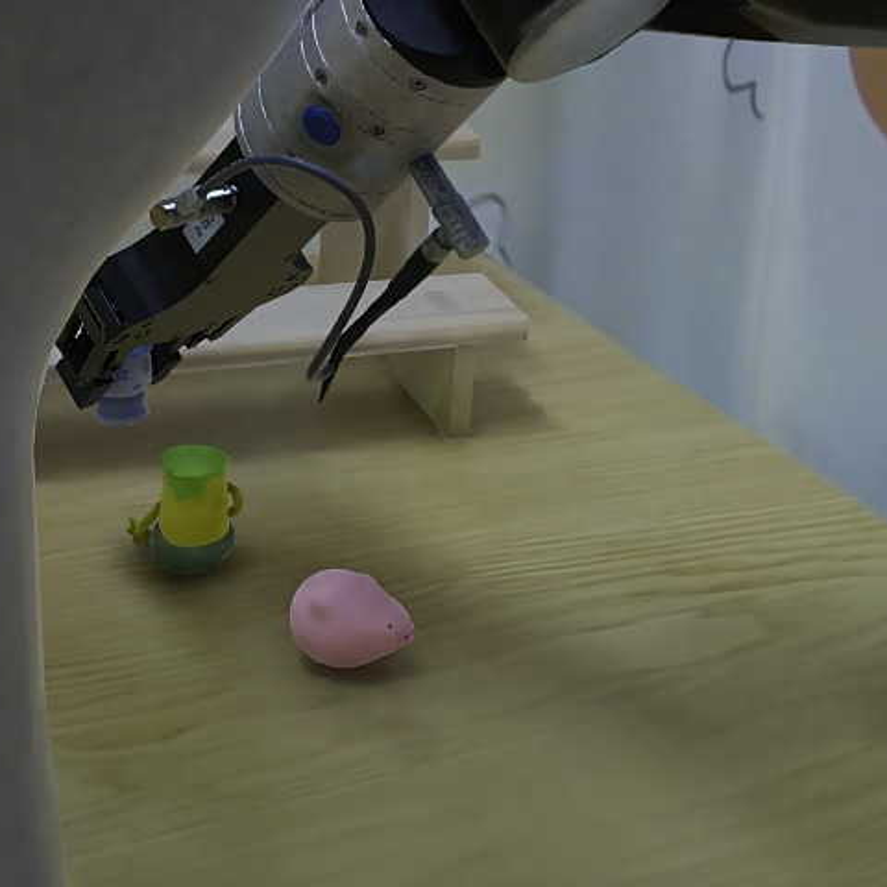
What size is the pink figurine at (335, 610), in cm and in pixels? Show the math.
True size ≈ 3.6 cm
Opposite edges: (305, 580), (380, 655)
Apparent size = √((380 − 305)² + (655 − 580)²) = 106 px
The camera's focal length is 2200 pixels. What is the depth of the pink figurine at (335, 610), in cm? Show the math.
Depth = focal length × true size / apparent size = 2200 × 3.6 / 106 = 74.7 cm
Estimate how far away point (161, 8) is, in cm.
28.8
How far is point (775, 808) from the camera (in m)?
0.684
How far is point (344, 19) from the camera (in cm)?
62.2
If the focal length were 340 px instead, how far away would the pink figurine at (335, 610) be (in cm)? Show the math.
Depth = focal length × true size / apparent size = 340 × 3.6 / 106 = 11.5 cm
